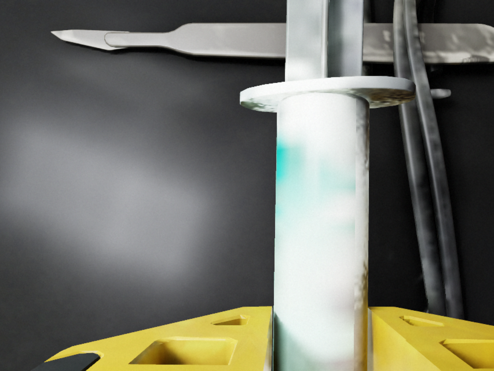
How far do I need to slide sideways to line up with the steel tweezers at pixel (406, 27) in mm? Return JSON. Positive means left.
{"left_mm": -33}
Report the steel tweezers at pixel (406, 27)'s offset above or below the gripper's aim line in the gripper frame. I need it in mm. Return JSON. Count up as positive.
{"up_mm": 57}
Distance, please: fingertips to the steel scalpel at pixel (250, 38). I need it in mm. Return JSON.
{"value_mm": 90}
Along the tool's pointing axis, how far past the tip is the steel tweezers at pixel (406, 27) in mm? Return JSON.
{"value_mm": 65}
